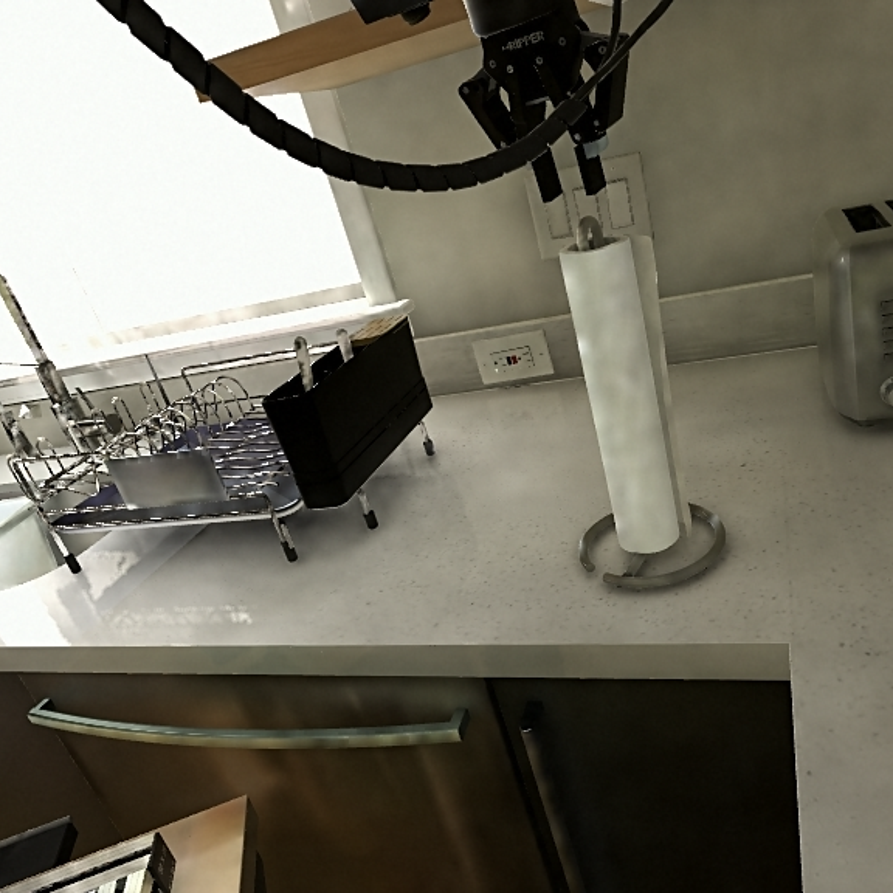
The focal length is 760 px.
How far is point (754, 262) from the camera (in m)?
1.07
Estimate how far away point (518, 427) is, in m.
1.08
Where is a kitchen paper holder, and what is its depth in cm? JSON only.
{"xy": [619, 582], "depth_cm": 67.6}
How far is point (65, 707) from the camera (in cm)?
90.2
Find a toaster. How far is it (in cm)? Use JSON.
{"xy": [889, 318], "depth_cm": 76.8}
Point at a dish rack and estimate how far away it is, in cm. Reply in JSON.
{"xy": [337, 459], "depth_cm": 84.1}
